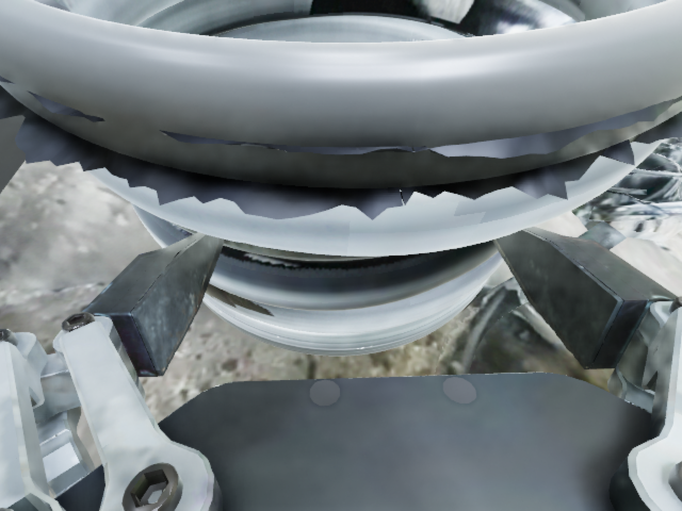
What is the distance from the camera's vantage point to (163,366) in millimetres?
80

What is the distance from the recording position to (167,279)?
83mm

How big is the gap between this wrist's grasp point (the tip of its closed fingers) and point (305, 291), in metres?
0.04

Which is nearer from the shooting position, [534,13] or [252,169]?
[252,169]

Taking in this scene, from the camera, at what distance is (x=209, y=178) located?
62 mm

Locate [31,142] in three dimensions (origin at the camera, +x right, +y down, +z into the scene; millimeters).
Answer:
(-67, -24, 68)

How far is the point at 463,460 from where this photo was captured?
0.04 metres

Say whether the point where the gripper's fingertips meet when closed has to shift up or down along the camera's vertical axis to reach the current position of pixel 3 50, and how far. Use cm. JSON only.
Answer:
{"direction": "up", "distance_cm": 2.0}

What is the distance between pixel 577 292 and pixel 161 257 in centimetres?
10.7

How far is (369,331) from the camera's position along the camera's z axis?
0.19 metres

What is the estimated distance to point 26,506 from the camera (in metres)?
0.03

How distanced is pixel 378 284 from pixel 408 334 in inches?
2.87

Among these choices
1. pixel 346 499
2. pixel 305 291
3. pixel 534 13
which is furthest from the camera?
pixel 534 13

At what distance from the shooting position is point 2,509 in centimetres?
2.8

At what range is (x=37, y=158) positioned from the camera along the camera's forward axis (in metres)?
0.07

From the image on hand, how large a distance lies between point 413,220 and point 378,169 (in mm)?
27

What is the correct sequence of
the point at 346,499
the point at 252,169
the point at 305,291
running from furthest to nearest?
the point at 305,291
the point at 252,169
the point at 346,499

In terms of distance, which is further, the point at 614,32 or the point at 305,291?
the point at 305,291

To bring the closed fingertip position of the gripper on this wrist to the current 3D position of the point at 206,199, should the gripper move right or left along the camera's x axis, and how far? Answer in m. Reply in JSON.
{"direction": "left", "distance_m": 0.029}

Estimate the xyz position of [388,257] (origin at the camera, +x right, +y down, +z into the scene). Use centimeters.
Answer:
(2.0, 0.1, 14.3)

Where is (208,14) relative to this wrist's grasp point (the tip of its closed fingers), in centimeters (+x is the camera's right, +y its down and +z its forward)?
(-9.8, -15.3, 9.2)

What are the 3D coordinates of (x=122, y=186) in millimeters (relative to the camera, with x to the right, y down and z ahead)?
(-62, -20, 92)

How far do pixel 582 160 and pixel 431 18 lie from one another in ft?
0.80

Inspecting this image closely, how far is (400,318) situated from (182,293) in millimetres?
118

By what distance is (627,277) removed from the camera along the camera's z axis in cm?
7.9

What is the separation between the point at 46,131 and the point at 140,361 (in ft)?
0.18

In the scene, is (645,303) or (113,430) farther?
(645,303)
